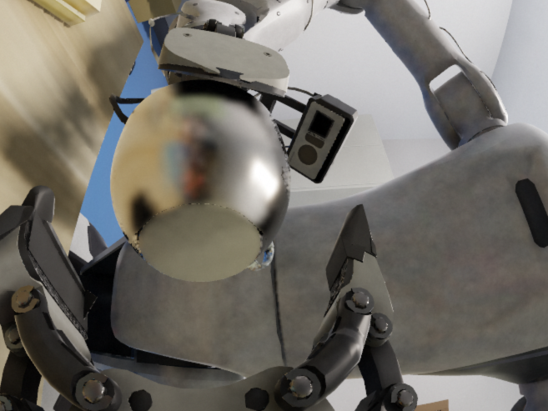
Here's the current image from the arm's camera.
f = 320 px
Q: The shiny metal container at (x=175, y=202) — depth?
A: 3.7 inches
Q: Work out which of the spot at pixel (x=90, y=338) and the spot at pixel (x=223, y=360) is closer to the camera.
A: the spot at pixel (x=223, y=360)
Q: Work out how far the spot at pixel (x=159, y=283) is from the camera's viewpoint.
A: 11.8 inches
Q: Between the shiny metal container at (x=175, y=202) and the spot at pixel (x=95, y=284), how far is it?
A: 25.5 inches
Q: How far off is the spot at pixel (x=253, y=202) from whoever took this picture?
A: 4.1 inches
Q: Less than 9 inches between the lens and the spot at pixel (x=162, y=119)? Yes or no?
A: yes
